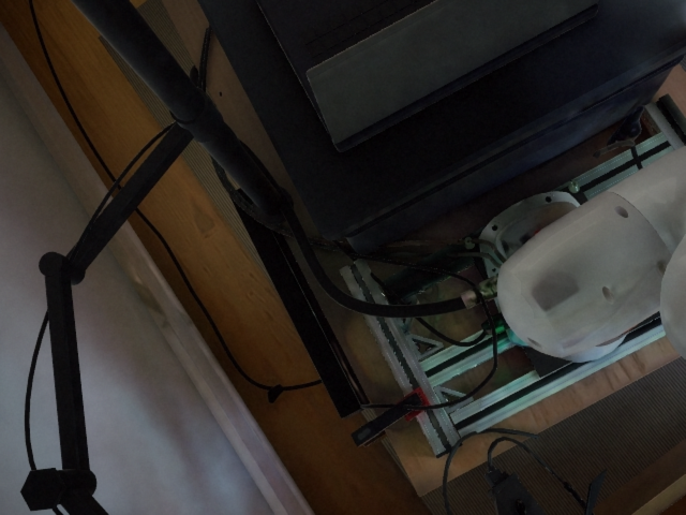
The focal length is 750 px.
> What depth does the camera see the spot at pixel column 546, row 329 at? Give it in m. Digits only.
0.60
> From this vantage point, how far off is the spot at pixel column 86, row 29? Give it in m. Digits only.
2.10
> Which object lies further away from the lens, the spot at pixel column 114, row 98 or the spot at pixel column 196, row 354?
spot at pixel column 114, row 98
> What's the spatial distance between the spot at pixel column 196, row 354 and the spot at pixel column 546, row 329? Give it in m. Digits only.
1.25
